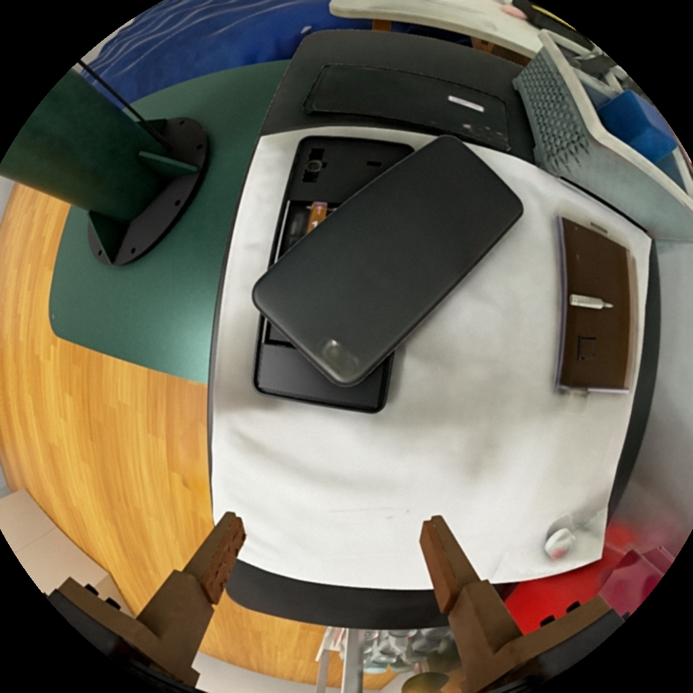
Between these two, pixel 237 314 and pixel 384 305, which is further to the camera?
pixel 237 314

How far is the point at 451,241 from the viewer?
138mm

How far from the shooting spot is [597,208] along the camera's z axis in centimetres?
15.0

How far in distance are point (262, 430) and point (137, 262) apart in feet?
0.945

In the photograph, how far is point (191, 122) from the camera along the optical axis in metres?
0.247

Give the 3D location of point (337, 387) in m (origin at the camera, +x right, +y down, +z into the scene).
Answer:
(-0.005, 0.023, 0.153)

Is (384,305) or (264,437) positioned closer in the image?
(384,305)

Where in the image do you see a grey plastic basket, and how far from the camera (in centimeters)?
(556, 124), 11.6 centimeters

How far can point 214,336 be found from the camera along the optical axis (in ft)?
0.571

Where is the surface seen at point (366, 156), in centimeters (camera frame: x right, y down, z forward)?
(1.3, -12.8, 15.0)

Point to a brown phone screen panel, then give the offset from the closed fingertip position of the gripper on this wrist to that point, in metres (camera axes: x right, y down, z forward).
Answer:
(613, 327), offset (0.230, -0.084, 0.067)

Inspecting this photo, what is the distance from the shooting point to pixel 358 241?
137mm

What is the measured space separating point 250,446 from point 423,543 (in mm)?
137

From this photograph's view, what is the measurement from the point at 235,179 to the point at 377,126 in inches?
7.21

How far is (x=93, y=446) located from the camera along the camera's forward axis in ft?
1.844

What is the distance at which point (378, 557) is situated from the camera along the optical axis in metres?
0.172

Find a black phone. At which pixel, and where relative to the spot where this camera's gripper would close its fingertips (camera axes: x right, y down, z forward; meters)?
(325, 277), offset (-0.006, -0.104, 0.056)

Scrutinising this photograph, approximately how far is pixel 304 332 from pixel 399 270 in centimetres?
6.0

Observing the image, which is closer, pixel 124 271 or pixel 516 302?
pixel 516 302

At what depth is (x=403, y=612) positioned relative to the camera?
0.176 m
